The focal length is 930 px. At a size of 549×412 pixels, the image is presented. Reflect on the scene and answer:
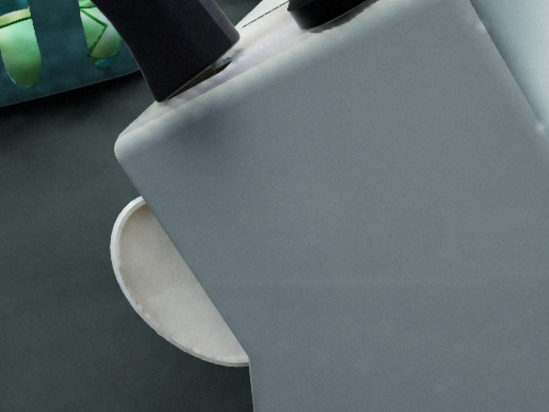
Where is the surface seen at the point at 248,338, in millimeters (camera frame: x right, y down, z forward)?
(-4, 22, 154)

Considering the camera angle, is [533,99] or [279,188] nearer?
[533,99]

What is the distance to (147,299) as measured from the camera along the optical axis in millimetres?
166

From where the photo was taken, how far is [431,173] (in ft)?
0.395

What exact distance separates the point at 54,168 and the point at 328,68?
0.228 meters

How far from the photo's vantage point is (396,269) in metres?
0.132

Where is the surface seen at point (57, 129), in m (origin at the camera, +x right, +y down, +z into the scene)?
(-0.081, -0.029, 0.352)

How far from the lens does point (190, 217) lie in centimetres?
14.4

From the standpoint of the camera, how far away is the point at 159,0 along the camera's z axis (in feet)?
0.432

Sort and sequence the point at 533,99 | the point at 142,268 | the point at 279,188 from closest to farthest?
the point at 533,99, the point at 279,188, the point at 142,268

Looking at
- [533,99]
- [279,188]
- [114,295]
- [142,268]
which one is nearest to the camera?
[533,99]

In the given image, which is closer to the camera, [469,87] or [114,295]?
[469,87]

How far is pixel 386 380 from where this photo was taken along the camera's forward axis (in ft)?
0.478

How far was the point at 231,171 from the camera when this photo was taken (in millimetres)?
135

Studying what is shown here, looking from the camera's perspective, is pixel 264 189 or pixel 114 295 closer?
pixel 264 189

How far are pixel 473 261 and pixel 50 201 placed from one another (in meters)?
0.214

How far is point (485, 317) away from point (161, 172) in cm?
5.2

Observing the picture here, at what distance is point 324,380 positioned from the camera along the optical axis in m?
0.152

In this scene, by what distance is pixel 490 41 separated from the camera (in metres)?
0.107

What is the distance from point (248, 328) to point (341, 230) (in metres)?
0.030

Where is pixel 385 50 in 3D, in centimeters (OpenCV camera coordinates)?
(1.3, -1.9, 11.3)

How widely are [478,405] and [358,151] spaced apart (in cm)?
4.5
